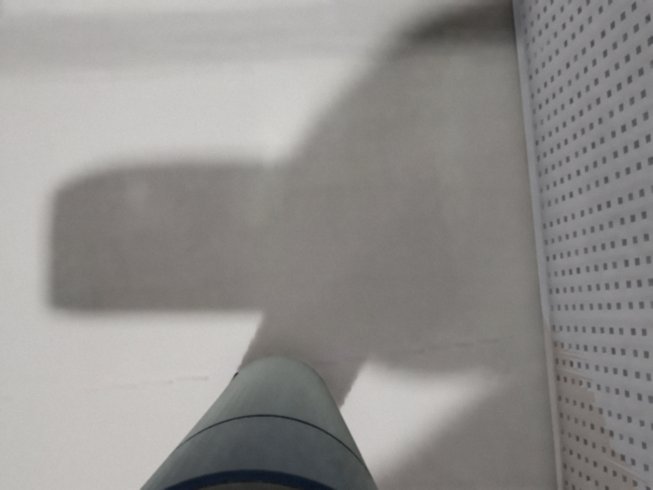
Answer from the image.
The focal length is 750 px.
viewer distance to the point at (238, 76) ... 9.6 inches
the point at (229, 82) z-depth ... 9.6 inches
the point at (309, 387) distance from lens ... 6.1 inches
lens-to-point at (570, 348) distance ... 8.9 inches
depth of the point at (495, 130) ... 9.7 inches
